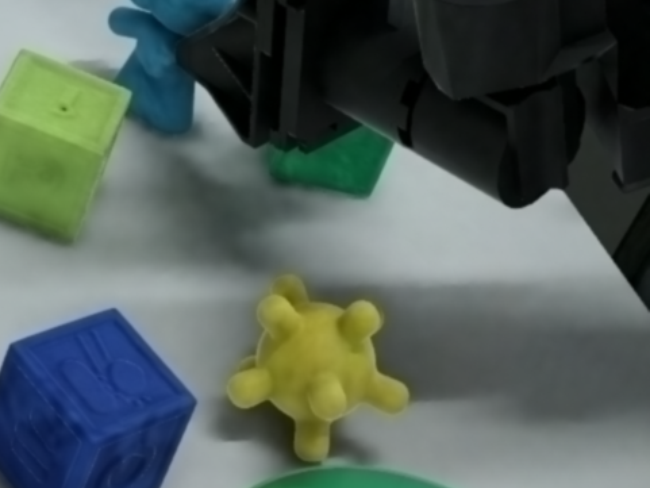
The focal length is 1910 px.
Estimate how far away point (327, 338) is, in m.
0.772
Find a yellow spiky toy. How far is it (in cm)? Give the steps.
Position in the image: (302, 348)
Edge pixels: (294, 451), (353, 302)
Span in the image = sqrt((353 - 294)^2 + (451 - 302)^2) = 160 px
Physical span ≈ 6.8 cm
Depth = focal length * physical span / span in the image = 1910 * 6.8 / 160 = 81.2 cm
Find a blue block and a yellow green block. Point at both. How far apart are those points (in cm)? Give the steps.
Blue block: at (106, 398), depth ≈ 70.4 cm
Yellow green block: at (58, 157), depth ≈ 82.7 cm
Gap across the image ≈ 9.0 cm
Depth gap = 82.7 - 70.4 = 12.3 cm
Distance = sqrt(gap across the image^2 + depth gap^2) = sqrt(9.0^2 + 12.3^2) = 15.2 cm
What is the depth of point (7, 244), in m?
0.838
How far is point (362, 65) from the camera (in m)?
0.807
